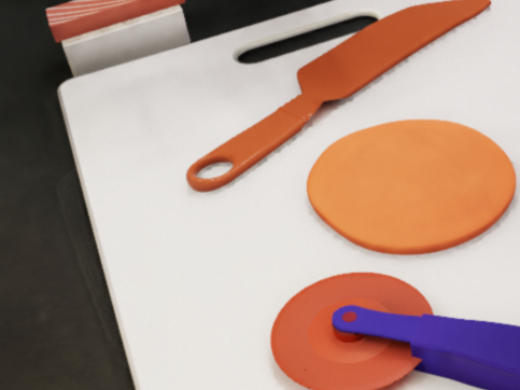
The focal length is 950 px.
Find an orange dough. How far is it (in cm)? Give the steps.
Position in the image: (424, 179)
Edges: (307, 187), (515, 187)
Size in pixels = 515 - 307 = 208 px
Physical size ≈ 8.7 cm
Depth = focal length · physical size / size in pixels = 950 · 8.7 / 208 = 39.7 cm
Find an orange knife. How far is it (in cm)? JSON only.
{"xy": [422, 22], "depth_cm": 50.1}
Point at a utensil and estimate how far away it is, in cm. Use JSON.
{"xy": [375, 314], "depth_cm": 33.8}
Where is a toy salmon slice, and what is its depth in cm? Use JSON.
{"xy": [140, 4], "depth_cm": 53.5}
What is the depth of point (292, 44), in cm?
52.8
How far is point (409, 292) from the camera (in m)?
0.350
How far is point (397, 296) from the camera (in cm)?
35.0
